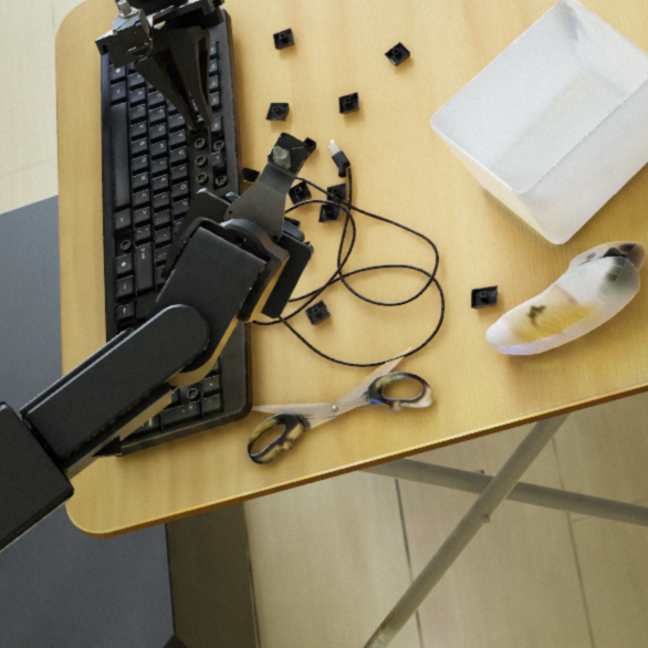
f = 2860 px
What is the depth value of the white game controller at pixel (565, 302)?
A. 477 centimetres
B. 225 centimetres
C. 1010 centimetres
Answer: B.
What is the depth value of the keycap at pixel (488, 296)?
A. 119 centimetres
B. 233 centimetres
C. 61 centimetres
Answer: B.
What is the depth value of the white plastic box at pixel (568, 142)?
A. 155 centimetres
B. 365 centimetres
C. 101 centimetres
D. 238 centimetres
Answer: D.
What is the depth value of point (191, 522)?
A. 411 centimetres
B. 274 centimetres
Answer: B.
